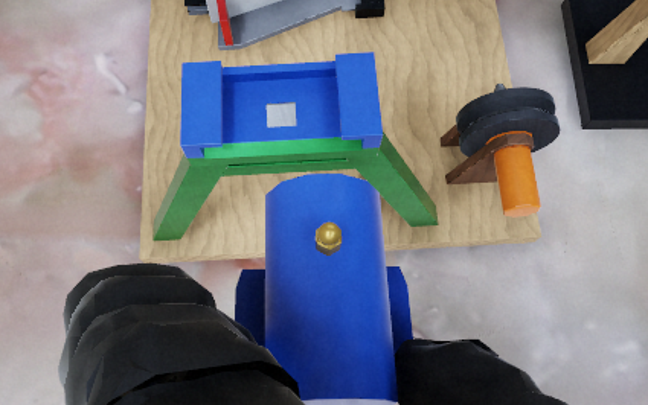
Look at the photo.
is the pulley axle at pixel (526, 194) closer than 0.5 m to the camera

yes

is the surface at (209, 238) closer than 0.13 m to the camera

no

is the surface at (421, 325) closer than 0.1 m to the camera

no

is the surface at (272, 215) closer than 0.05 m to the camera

no

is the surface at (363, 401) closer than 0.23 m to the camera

yes

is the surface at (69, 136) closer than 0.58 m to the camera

yes

